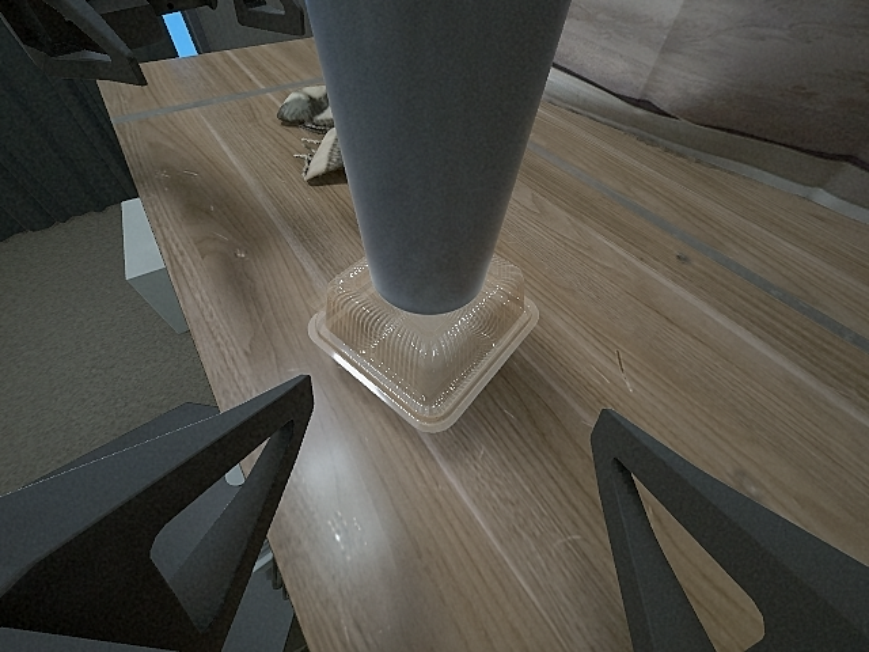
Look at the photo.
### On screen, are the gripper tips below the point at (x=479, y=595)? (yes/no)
No.

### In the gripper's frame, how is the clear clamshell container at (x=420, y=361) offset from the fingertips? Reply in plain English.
The TCP reaches the clear clamshell container at (x=420, y=361) after a tool-frame translation of 0.019 m left, 0.031 m down and 0.063 m forward.

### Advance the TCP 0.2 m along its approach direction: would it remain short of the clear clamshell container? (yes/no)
no

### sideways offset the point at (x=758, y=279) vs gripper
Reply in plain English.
For the fingers to line up with the point at (x=758, y=279), the hand should shift 0.300 m right.

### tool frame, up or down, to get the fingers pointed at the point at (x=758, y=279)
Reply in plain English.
For pointing at the point at (x=758, y=279), the required vertical shift in the tool frame is down.

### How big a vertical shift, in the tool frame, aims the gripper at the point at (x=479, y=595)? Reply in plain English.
Measured in the wrist cam image, the point at (x=479, y=595)'s vertical distance from the end effector's aim line is 0.148 m down.

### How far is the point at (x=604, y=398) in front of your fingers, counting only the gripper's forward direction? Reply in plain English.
Along the tool axis, the point at (x=604, y=398) sits beyond the tool tip by 0.127 m.

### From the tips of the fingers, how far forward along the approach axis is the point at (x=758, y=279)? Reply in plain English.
The approach depth from the fingertips to the point at (x=758, y=279) is about 0.268 m.

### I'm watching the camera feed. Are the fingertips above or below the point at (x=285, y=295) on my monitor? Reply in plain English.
In the photo, the fingertips are below the point at (x=285, y=295).

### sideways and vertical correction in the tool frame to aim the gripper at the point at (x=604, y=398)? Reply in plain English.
In the gripper frame, pointing the fingers straight at the point at (x=604, y=398) calls for a shift of 0.115 m right and 0.105 m down.

